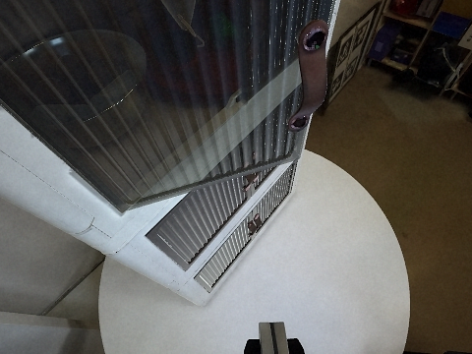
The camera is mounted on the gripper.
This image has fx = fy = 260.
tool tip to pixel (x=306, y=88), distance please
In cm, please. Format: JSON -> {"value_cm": 15.3}
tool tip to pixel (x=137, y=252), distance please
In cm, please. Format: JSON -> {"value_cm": 24.7}
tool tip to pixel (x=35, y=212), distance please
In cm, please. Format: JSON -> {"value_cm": 18.6}
